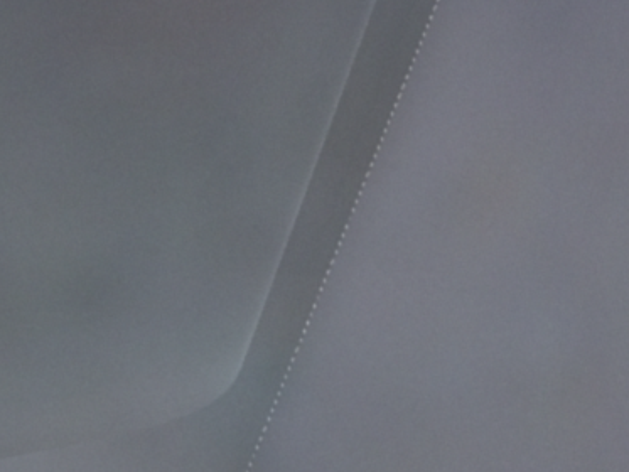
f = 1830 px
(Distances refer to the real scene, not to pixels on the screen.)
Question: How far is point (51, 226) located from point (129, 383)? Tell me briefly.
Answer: Around 5.5 cm, point to point.

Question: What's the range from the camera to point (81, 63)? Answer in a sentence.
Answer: I'd say 33.3 cm.

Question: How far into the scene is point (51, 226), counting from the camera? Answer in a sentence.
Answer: That's 35.5 cm.

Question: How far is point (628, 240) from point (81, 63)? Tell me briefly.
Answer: 12.4 cm or so.

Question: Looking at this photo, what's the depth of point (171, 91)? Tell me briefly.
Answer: Depth: 35.0 cm.

